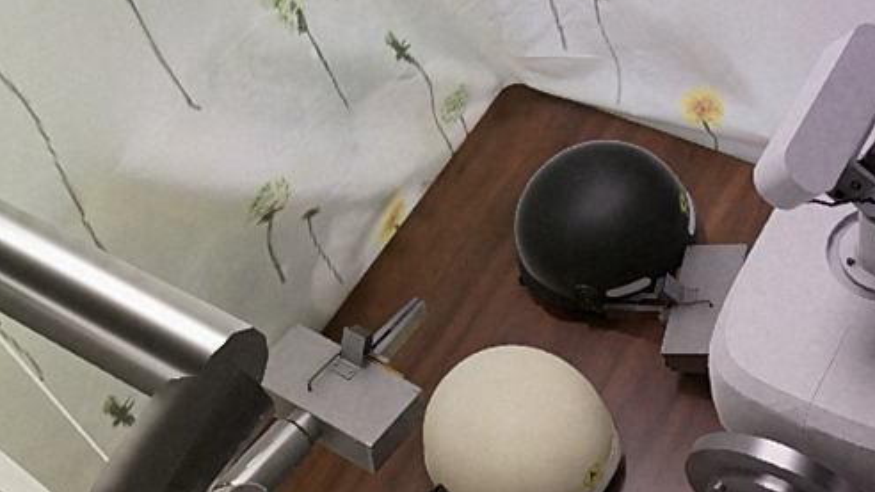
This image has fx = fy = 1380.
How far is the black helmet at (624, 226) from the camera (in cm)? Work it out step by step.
True size ≈ 24.1 cm
Edges: (516, 226), (698, 226)
Size in pixels = 698 - 516 = 182 px
Depth = focal length × true size / size in pixels = 1380 × 24.1 / 182 = 182.7 cm
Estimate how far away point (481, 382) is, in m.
1.655
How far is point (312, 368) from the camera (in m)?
1.399
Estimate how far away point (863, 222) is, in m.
1.036
